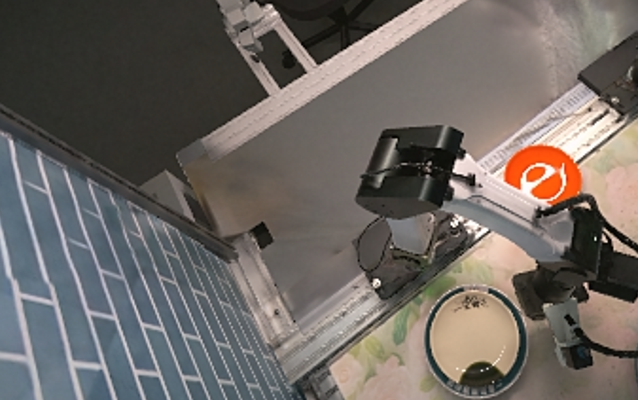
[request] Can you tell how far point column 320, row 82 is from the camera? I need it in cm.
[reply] around 117.5 cm
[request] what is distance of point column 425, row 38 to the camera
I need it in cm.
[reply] around 111.3 cm
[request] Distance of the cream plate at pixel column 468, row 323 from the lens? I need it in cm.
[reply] around 83.2 cm
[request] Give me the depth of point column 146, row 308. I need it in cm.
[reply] around 66.4 cm
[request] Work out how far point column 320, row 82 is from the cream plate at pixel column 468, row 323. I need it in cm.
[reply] around 66.5 cm
